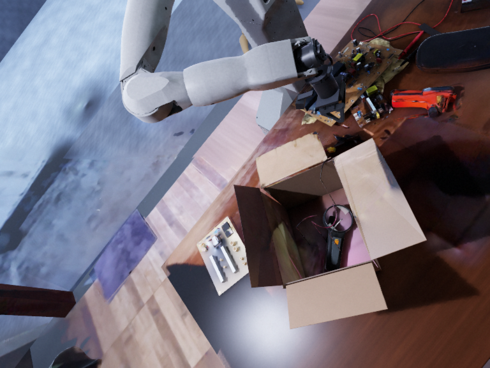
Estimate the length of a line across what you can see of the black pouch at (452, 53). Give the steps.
True size ≈ 13.1 cm
Opposite edges: (452, 73), (453, 31)
Size in the image = sqrt((453 - 452)^2 + (73 - 31)^2) = 42 px
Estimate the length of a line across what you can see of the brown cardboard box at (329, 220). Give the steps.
True size ≈ 46.2 cm
Opposite edges: (312, 132), (349, 316)
Size in the image = sqrt((349 - 312)^2 + (316 - 132)^2) = 188 px
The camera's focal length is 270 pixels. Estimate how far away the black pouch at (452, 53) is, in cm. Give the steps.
Depth = focal length * true size / size in the image = 270 * 13.1 / 42 = 84.2 cm
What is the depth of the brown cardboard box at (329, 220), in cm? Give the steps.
Depth = focal length * true size / size in the image = 270 * 46.2 / 188 = 66.4 cm
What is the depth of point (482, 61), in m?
0.755
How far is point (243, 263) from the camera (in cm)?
90.4
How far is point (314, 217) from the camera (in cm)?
85.5
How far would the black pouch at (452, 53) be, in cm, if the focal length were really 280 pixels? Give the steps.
Depth = focal length * true size / size in the image = 280 * 13.1 / 42 = 87.3 cm
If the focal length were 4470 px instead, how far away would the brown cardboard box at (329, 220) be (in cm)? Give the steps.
Depth = focal length * true size / size in the image = 4470 * 46.2 / 188 = 1098.5 cm
